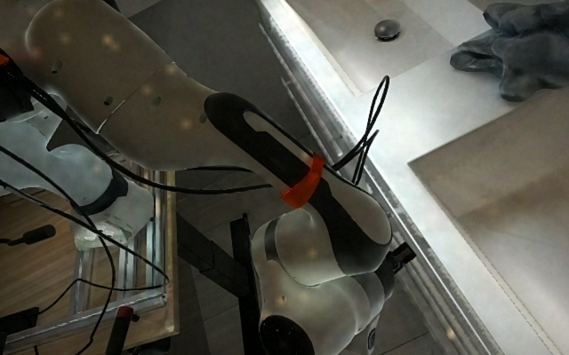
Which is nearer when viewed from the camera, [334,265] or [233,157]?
[233,157]

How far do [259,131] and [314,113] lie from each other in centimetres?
58.4

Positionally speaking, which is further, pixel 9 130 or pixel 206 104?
pixel 9 130

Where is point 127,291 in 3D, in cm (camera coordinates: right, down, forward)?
(-35.1, 25.5, 82.1)

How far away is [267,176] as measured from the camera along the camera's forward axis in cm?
36.5

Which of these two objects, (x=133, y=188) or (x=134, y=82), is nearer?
(x=134, y=82)

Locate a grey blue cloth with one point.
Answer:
(518, 51)

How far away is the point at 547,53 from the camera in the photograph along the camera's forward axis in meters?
0.615

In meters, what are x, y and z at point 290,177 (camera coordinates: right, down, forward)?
(0.006, 0.000, 0.360)

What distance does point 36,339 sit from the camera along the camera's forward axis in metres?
0.820

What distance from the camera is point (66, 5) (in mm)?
327

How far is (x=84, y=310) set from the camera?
0.837 meters

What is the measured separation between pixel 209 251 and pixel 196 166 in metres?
0.865

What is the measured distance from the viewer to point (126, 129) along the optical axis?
13.77 inches

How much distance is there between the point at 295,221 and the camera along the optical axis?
42.4 centimetres

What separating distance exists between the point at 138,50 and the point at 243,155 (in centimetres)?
14.0

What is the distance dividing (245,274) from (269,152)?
1182mm

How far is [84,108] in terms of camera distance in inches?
13.57
